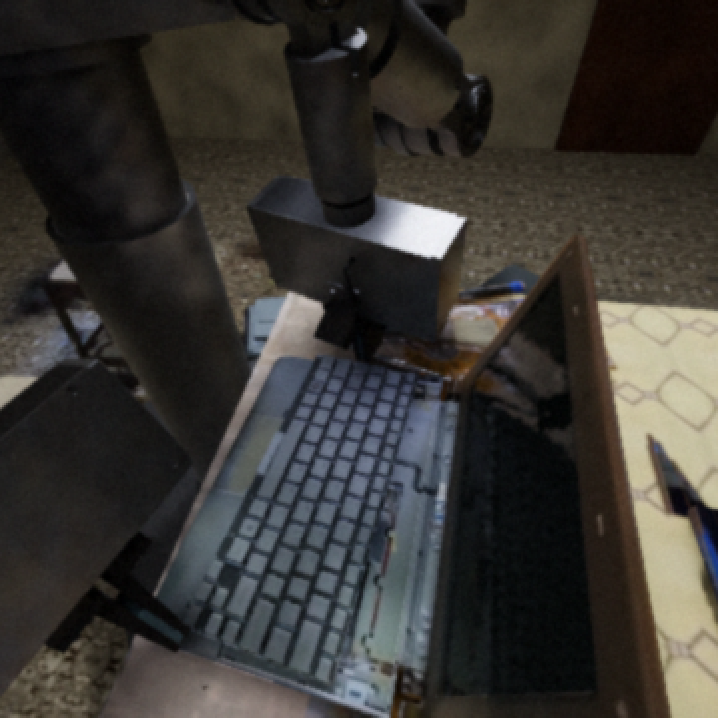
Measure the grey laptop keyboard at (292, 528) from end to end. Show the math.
Real size ≈ 24.8 cm
Opposite edges: (257, 656), (339, 359)
Apparent size = sqrt((339 - 257)^2 + (656 - 359)^2) = 308 px
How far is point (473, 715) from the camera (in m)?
0.202
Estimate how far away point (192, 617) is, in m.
0.287
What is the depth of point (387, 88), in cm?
28.9
